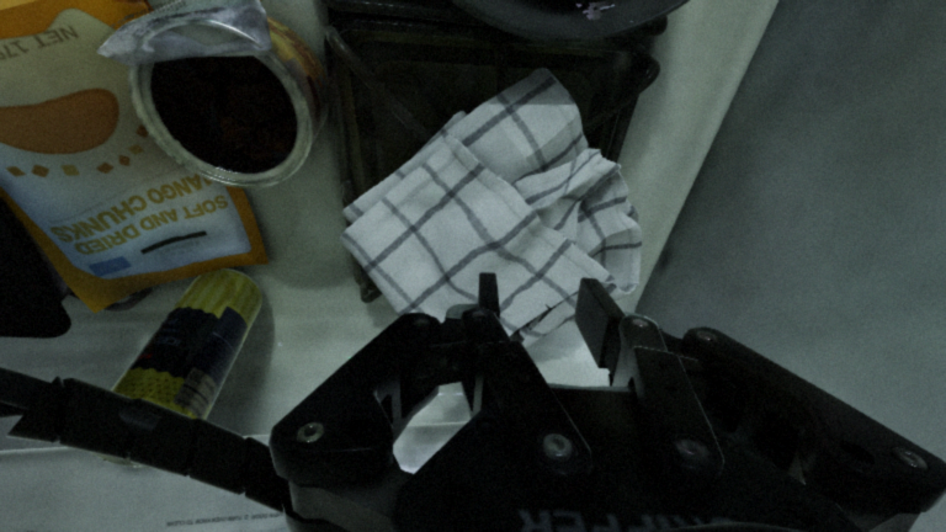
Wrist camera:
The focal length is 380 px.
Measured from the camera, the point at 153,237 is twenty-eight centimetres away.
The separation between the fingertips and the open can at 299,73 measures seventeen centimetres.
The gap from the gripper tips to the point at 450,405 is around twenty-two centimetres.
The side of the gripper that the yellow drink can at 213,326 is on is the left.
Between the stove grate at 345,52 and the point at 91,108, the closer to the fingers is the stove grate at 345,52.
